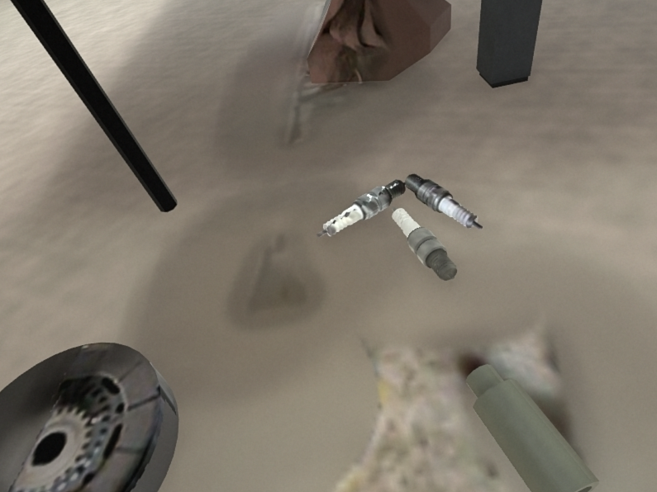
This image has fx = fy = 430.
Query: Which has more distance from the camera: the spark plug at x=438, y=201 or the small socket at x=507, y=403?
Result: the spark plug
Query: distance from camera to the spot at pixel x=16, y=459? Roughly is fine. Don't use digits.
Result: twenty-two centimetres
Query: What's the straight distance from the spark plug at x=438, y=201 over to the small socket at x=507, y=403? Roughly is fine. Don't use digits.
Result: sixteen centimetres
Query: For the spot at pixel x=411, y=222 and the spot at pixel x=349, y=0, whose distance to the camera is larger?
Result: the spot at pixel x=349, y=0
Query: please estimate depth for the spot at pixel x=151, y=423
Roughly is fine. Don't use digits.
Result: twenty-two centimetres
Query: How far does the camera sit from the spot at pixel x=64, y=482? Roughly is fine. Don't use digits.
Result: twenty-one centimetres
Query: I want to know how far the spot at pixel x=540, y=463 is from the camera. Roughly is fine. Don't use digits.
Result: eighteen centimetres
